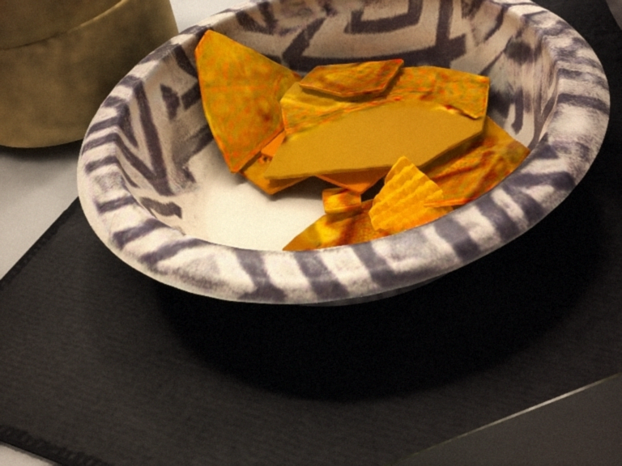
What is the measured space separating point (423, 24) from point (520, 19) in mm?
41

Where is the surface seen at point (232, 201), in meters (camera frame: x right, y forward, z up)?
(-0.025, 0.290, 0.010)

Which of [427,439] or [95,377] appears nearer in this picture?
[427,439]

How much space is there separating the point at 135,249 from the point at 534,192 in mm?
99

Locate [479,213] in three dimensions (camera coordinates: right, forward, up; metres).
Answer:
(0.039, 0.212, 0.005)

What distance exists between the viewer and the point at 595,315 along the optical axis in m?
0.232

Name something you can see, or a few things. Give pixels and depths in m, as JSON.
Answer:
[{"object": "corn chip", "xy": [417, 186], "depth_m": 0.259}]

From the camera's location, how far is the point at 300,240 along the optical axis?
26.7 centimetres

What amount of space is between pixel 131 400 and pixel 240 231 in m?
0.065

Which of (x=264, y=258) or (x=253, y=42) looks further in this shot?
(x=253, y=42)

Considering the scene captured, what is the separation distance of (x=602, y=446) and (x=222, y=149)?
211 millimetres

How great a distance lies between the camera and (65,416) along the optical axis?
0.786 ft

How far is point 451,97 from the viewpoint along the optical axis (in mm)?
283

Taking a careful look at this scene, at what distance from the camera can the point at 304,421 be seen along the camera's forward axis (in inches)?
8.83

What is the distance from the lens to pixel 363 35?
31.3 cm

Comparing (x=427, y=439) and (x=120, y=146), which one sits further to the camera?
(x=120, y=146)

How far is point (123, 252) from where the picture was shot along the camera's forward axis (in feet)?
0.760

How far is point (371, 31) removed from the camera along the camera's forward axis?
0.311 m
